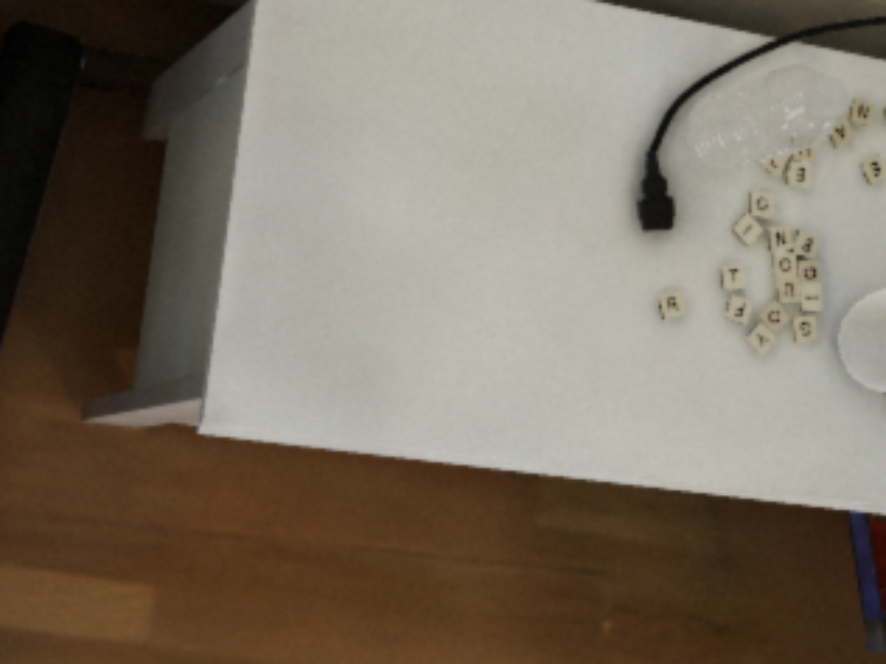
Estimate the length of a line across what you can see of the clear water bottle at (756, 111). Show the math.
Actual span ≈ 6.1 cm
Opposite edges: (745, 81), (774, 159)
Apparent span = √((774 − 745)² + (159 − 81)²) = 83 px
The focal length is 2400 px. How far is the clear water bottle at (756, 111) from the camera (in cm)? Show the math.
Distance from the camera = focal length × actual span / apparent span = 2400 × 6.1 / 83 = 176.4 cm
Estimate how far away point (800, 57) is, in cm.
190.8
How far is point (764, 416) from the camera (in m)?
1.86
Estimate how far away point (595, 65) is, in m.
1.84
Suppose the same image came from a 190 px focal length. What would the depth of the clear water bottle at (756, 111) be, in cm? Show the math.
Distance from the camera = focal length × actual span / apparent span = 190 × 6.1 / 83 = 14.0 cm
